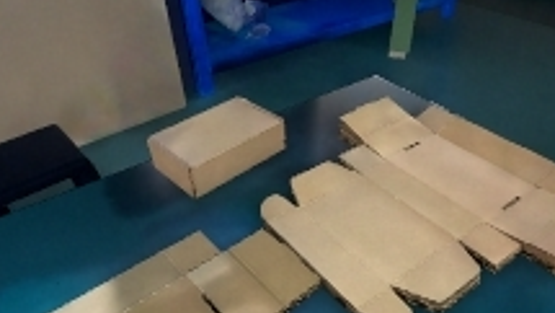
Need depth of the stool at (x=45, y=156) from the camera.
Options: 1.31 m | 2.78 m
1.31 m
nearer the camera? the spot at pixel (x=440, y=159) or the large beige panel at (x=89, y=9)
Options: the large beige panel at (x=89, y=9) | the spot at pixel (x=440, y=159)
the spot at pixel (x=440, y=159)
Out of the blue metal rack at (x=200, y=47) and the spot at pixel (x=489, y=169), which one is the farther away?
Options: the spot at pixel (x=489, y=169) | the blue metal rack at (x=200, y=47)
the blue metal rack at (x=200, y=47)
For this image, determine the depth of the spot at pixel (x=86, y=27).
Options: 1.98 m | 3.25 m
1.98 m
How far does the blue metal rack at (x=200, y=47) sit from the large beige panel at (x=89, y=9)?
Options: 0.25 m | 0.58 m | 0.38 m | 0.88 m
0.58 m
